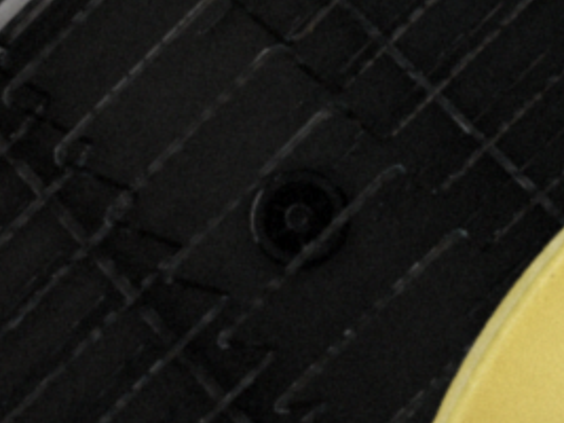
Operator: What is the range offset of the black dish rack @ x=237, y=271 behind the spot at pixel x=438, y=421?
Robot: 30.7 cm
Operator: Which is further into the scene, the spot at pixel x=74, y=134 or the spot at pixel x=260, y=11?
Robot: the spot at pixel x=260, y=11
Operator: Would the spot at pixel x=455, y=314 be more than 90 cm from the camera in this shot?
Robot: no
Operator: How far into the scene is the spot at pixel x=527, y=13, counting from the camera?
Robot: 44.9 cm
Operator: does the spot at pixel x=366, y=45 exceed 91 cm in distance from the camera
Robot: no
Operator: Along the viewing direction, how far away is the spot at pixel x=366, y=225?
Robot: 45.2 cm
Operator: How far apart are the spot at pixel x=260, y=11 and the black dish rack @ x=237, y=271 in real space, point to point?
Robot: 11.3 cm
